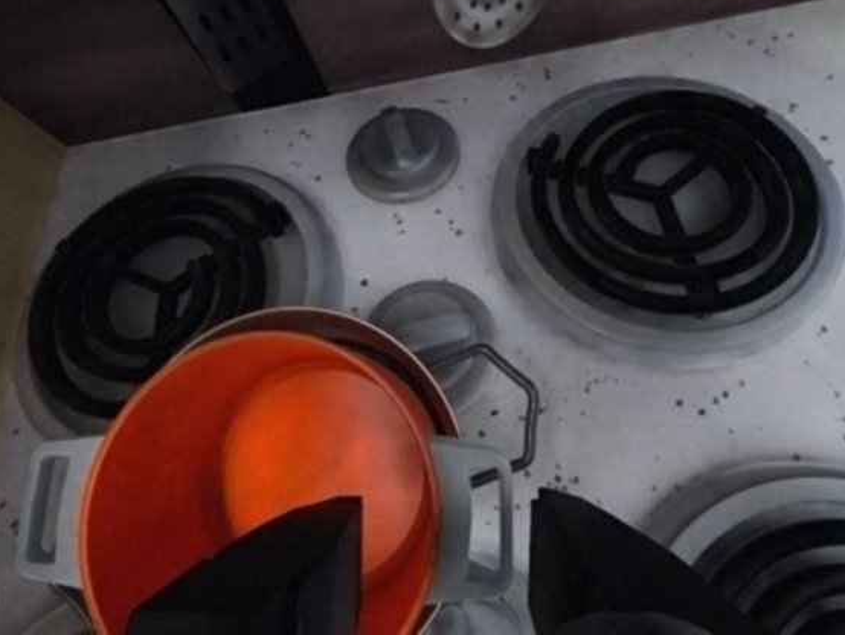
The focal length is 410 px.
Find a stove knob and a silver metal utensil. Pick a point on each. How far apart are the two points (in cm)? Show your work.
Stove knob: at (415, 148), depth ≈ 18.1 cm
Silver metal utensil: at (476, 37), depth ≈ 17.3 cm
Offset across the image ≈ 5.2 cm
Depth offset = 18.1 − 17.3 = 0.8 cm
Straight-line distance = √(offset across the image² + depth offset²) = √(5.2² + 0.8²) = 5.3 cm
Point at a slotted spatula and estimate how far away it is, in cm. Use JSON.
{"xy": [244, 20], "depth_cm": 15.1}
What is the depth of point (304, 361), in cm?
13.6
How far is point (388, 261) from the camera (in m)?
0.174
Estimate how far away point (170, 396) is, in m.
0.107
